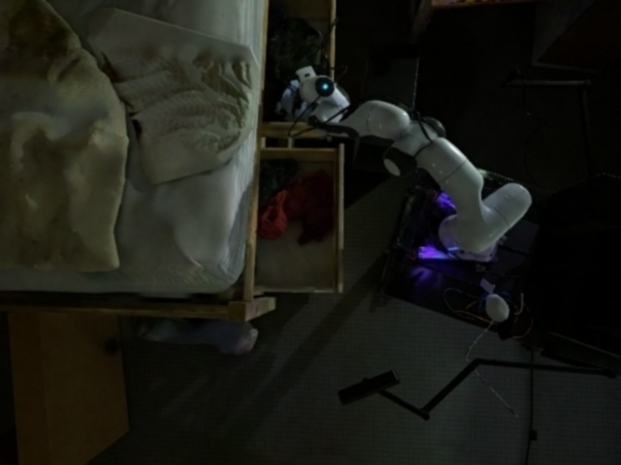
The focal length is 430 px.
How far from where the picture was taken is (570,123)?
2533 mm

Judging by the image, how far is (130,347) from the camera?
2399 mm

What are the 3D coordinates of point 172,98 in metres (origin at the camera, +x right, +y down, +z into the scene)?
(-0.424, -0.412, 1.321)

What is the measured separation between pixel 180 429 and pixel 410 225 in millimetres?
1679

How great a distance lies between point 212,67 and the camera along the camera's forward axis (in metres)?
1.336

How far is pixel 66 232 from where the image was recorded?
47.87 inches

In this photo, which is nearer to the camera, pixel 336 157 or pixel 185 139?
pixel 185 139

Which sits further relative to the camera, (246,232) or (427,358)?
(427,358)

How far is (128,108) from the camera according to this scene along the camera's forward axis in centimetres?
132.2

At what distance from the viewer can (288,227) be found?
190.3 centimetres

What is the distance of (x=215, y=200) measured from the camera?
4.275ft

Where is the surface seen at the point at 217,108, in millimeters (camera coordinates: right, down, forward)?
(-282, -377, 1312)

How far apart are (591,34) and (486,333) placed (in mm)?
1656

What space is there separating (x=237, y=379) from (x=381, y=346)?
817 millimetres

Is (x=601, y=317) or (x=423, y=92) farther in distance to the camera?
(x=423, y=92)

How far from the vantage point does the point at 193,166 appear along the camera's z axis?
4.274 ft

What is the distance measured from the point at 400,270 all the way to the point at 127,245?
39.14 inches
